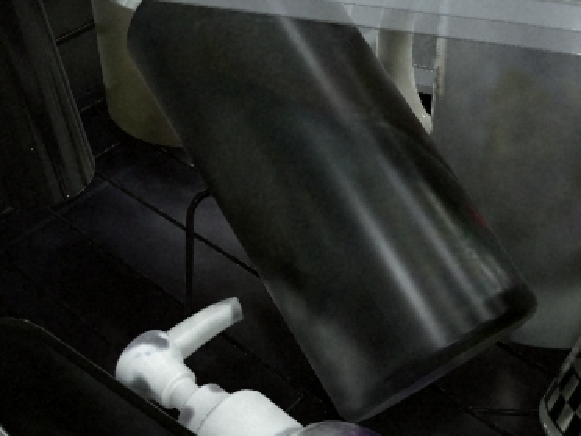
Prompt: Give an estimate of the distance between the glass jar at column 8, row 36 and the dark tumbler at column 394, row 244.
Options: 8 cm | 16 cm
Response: 16 cm

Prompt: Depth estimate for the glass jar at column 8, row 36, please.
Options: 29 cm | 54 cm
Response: 29 cm

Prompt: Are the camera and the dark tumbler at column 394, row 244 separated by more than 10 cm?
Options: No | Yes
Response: Yes

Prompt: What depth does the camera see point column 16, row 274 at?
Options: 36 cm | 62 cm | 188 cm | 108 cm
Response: 36 cm

